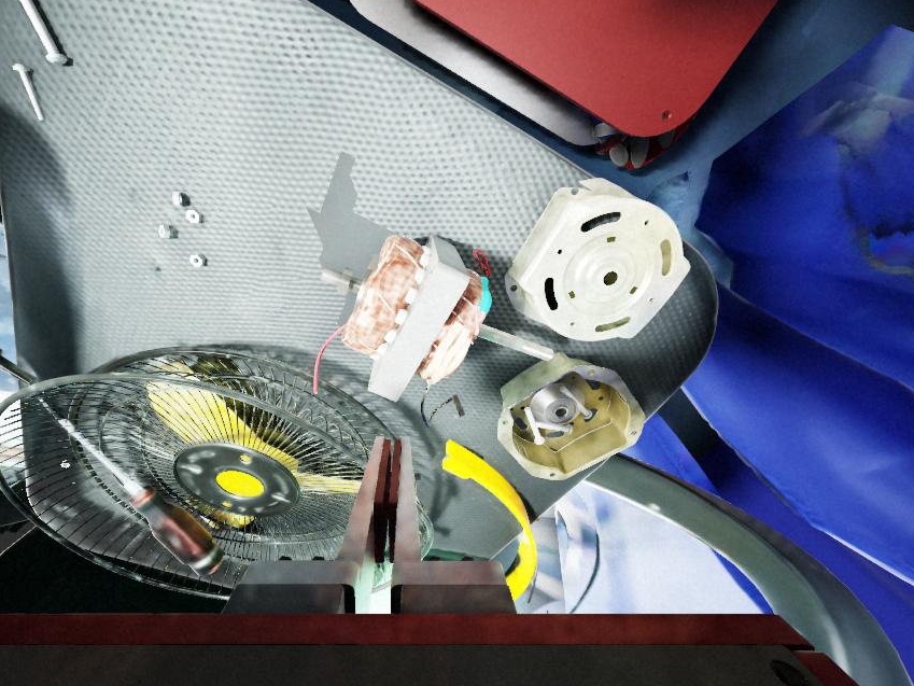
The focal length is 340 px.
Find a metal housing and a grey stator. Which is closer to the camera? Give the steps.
Metal housing: at (548, 404), depth ≈ 26.6 cm
Grey stator: at (433, 298), depth ≈ 15.7 cm
Depths: 15.7 < 26.6
Closer: grey stator
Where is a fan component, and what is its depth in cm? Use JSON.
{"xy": [277, 478], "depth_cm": 27.6}
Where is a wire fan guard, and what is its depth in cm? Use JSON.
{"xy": [250, 359], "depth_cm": 20.8}
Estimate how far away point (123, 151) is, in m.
0.199
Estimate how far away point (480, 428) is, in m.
0.290
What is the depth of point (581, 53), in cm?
41.5
